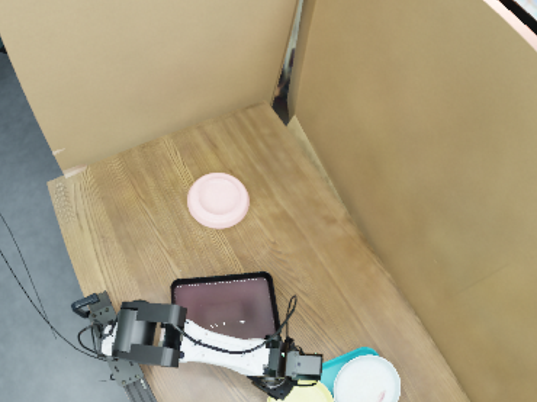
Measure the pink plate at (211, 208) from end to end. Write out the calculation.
True size ≈ 17.8 cm
Edge pixels: (197, 179), (239, 222)
Size in the image = √((239 − 197)² + (222 − 179)²) = 60 px
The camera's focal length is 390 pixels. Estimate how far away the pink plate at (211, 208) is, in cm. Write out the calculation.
Distance = focal length × true size ÷ size in the image = 390 × 17.8 ÷ 60 = 115.7 cm
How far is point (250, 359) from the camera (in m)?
0.585
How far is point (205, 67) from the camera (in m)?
1.080
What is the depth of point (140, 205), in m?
1.097
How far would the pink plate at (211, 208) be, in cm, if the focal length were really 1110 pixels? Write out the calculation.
Distance = focal length × true size ÷ size in the image = 1110 × 17.8 ÷ 60 = 329.3 cm
